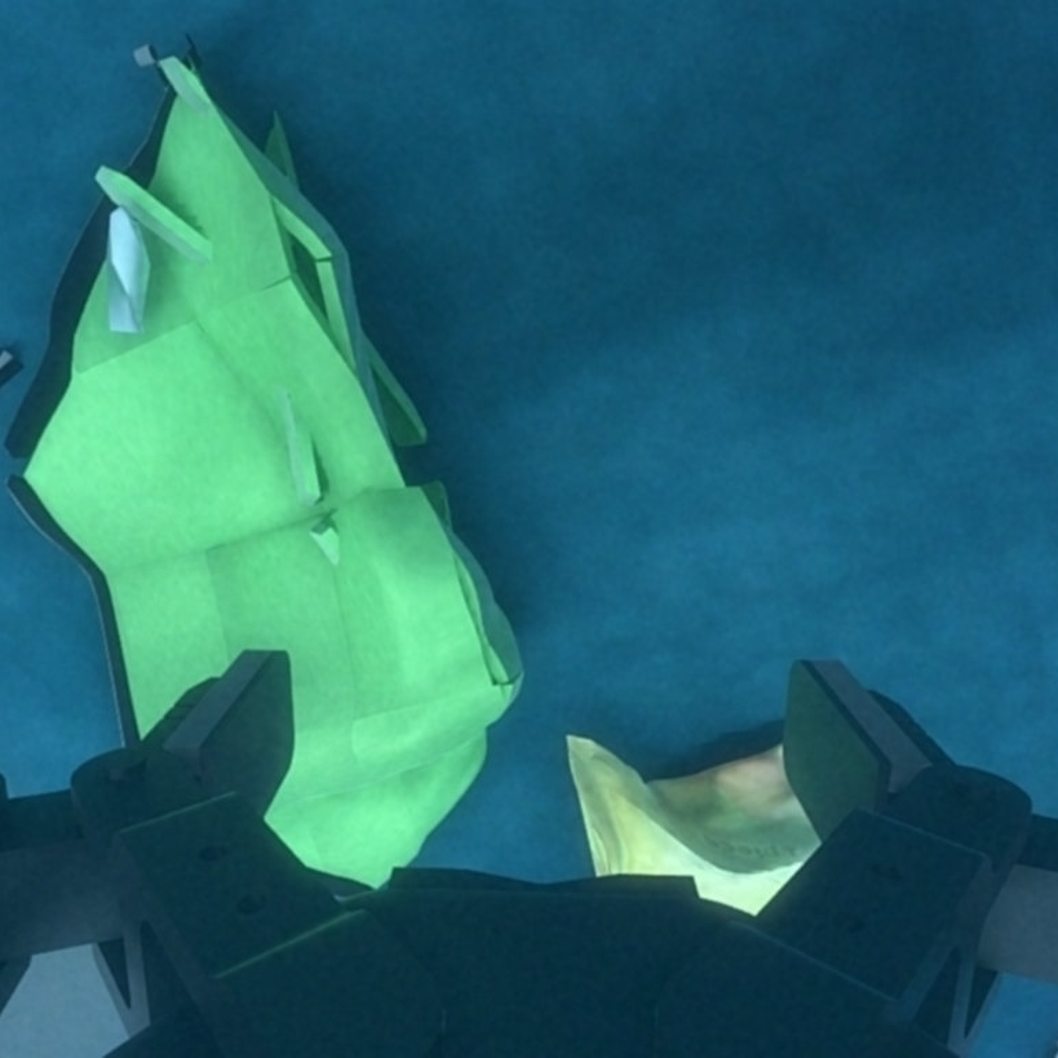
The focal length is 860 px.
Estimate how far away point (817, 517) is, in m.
0.24
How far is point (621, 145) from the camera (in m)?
0.22
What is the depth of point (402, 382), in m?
0.24
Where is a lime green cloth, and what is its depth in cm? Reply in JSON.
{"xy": [154, 449], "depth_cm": 22.0}
